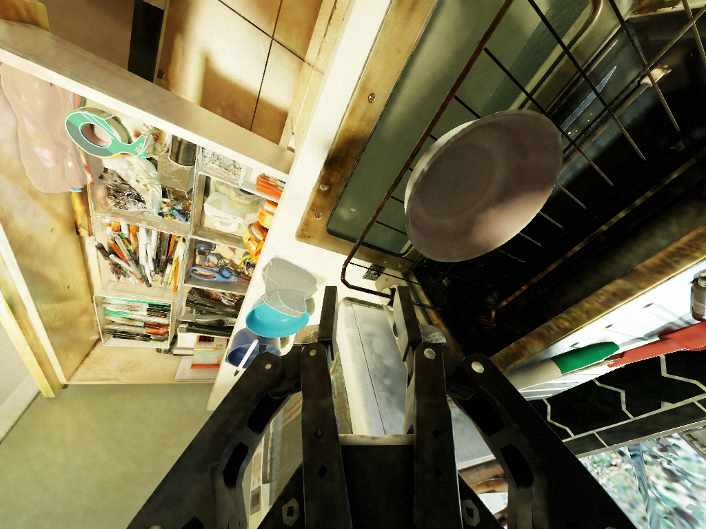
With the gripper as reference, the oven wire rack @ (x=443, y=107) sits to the right.
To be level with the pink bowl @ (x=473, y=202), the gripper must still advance 10.4 centimeters.
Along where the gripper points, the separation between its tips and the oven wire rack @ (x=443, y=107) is 9.6 centimeters.
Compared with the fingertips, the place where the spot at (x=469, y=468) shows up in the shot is lower.
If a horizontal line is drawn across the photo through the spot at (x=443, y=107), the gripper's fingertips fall below it.
